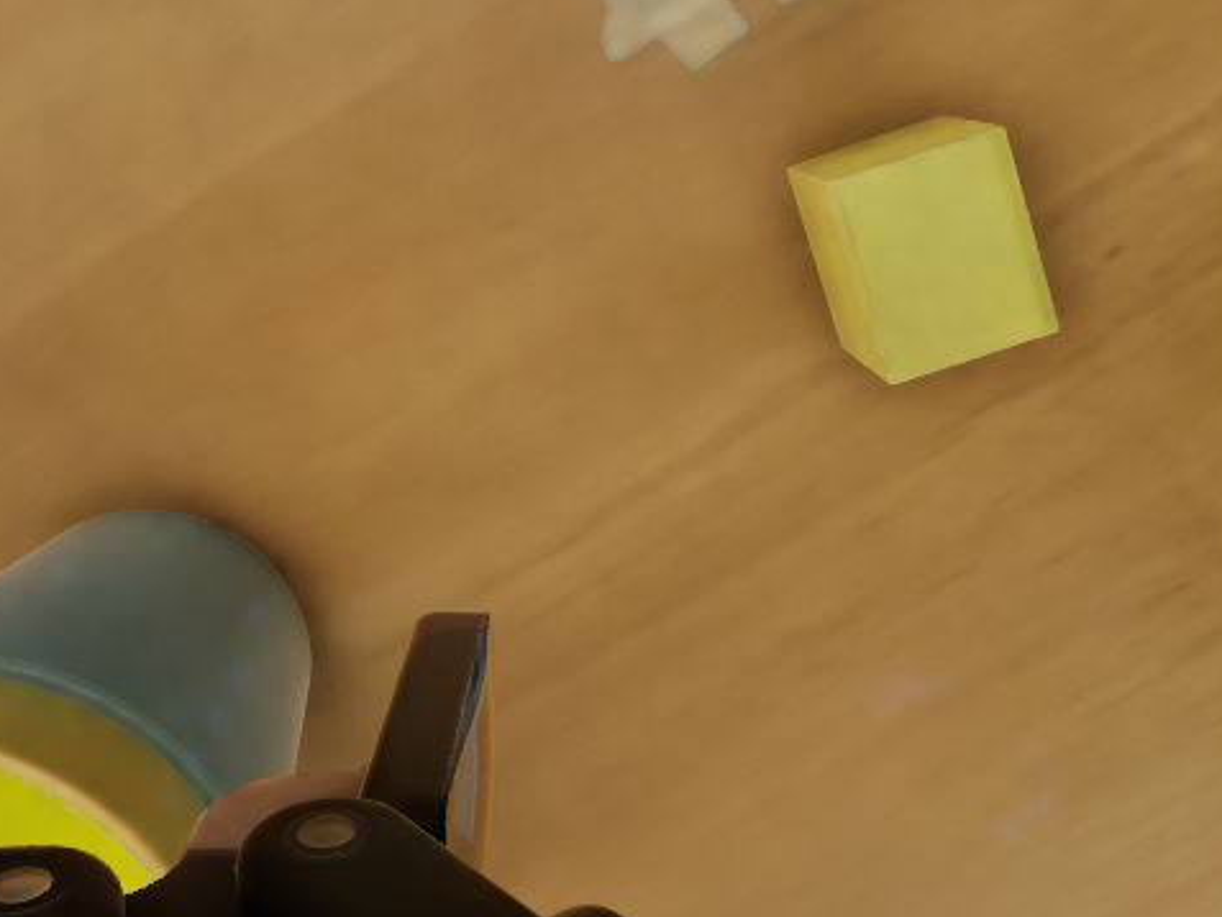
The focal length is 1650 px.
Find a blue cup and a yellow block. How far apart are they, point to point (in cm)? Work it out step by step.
Blue cup: pixel (129, 592), depth ≈ 25.1 cm
Yellow block: pixel (926, 234), depth ≈ 25.2 cm
Gap in the image plane ≈ 13.3 cm
Depth gap = 25.2 - 25.1 = 0.1 cm
Straight-line distance = √(gap in the image plane² + depth gap²) = √(13.3² + 0.1²) = 13.3 cm
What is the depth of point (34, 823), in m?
0.28
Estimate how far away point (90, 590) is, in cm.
24.8
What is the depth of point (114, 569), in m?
0.26
